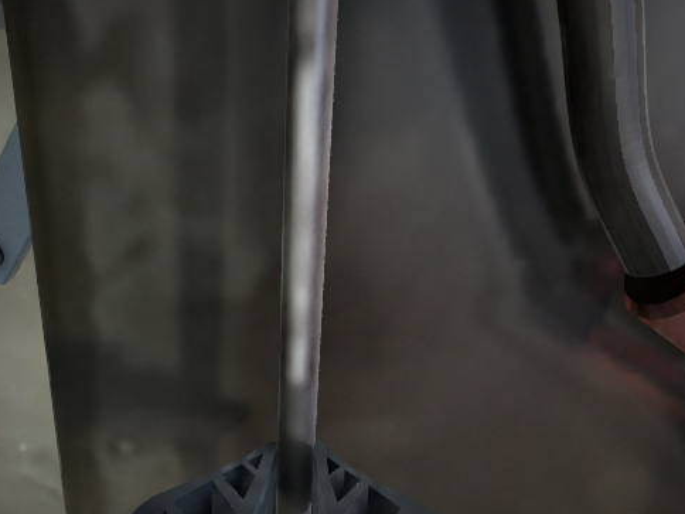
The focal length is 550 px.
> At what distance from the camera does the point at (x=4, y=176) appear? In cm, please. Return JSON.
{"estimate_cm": 81.1}
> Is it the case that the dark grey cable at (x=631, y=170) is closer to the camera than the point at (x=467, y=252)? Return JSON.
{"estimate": true}
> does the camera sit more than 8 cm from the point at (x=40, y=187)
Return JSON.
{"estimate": true}
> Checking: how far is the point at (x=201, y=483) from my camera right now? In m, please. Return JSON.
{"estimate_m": 0.086}
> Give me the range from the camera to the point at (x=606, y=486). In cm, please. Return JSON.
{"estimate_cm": 14.6}
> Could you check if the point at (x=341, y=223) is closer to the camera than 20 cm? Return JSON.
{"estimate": true}
